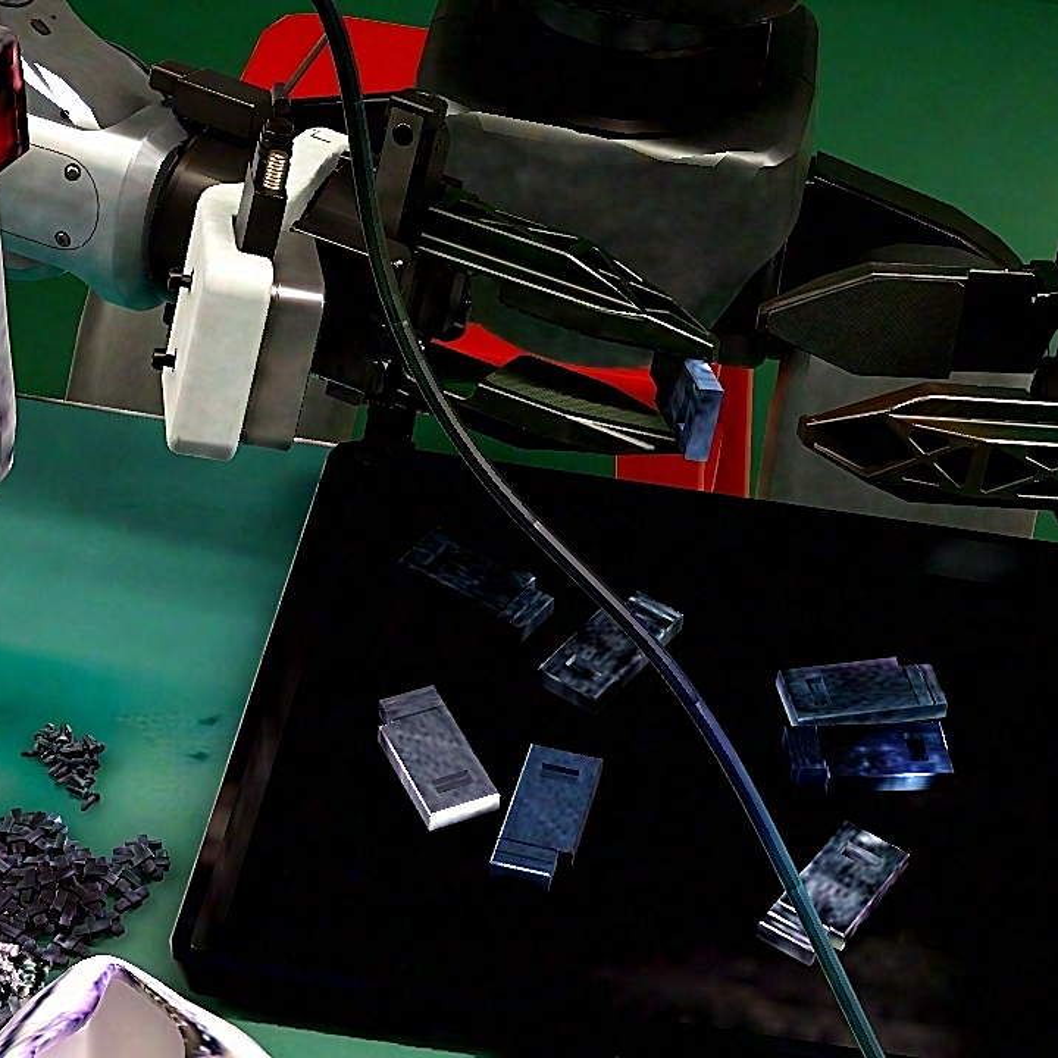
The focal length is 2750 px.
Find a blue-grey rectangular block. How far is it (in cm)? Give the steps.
Pixel: (684, 394)
Edge pixels: (675, 440), (691, 358)
Size in pixels = sqrt((691 - 675)^2 + (440 - 358)^2) = 84 px
True size: about 2.0 cm
Depth = focal length * true size / size in pixels = 2750 * 2.0 / 84 = 65.5 cm
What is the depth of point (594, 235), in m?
0.893
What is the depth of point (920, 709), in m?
0.722
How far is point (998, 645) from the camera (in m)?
0.750
